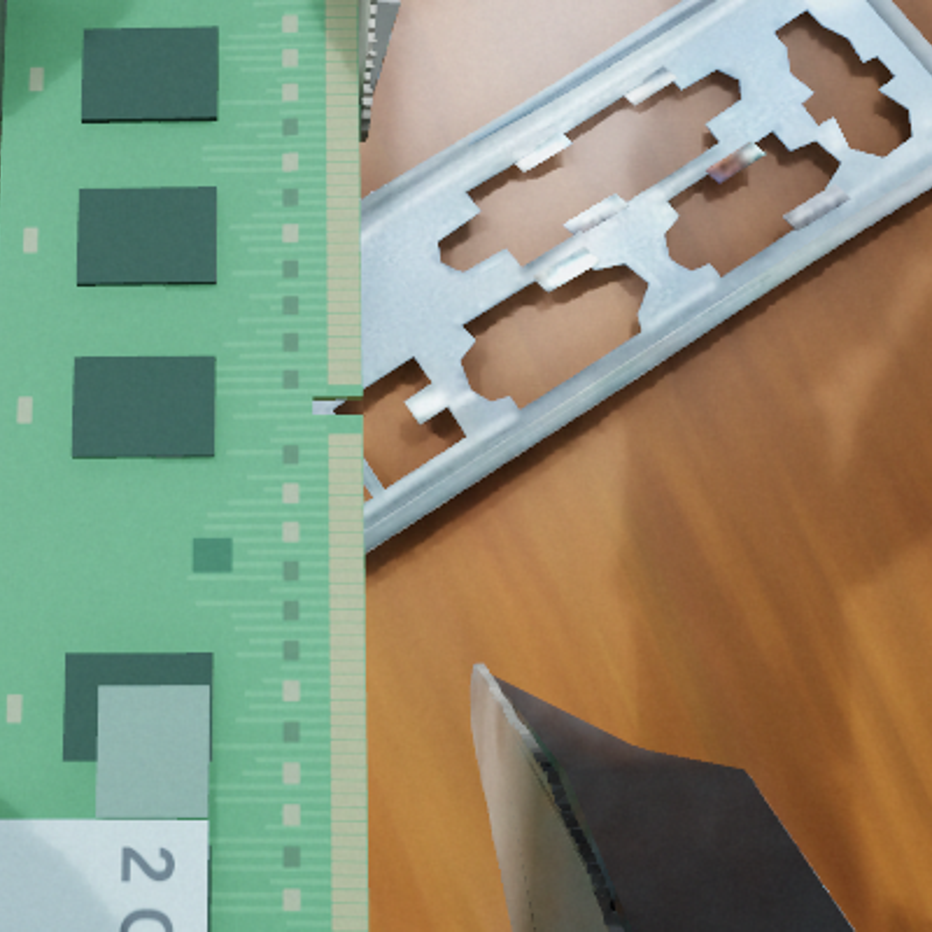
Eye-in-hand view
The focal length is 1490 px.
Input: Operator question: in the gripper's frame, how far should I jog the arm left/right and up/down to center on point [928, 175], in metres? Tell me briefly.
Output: It's 0.115 metres right and 0.034 metres up.
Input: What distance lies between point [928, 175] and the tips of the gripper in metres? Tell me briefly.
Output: Approximately 0.180 metres.
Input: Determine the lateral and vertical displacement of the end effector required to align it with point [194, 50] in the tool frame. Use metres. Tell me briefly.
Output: It needs 0.001 metres right and 0.052 metres up.
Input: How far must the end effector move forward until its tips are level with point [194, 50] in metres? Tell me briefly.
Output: About 0.015 metres along the axis.
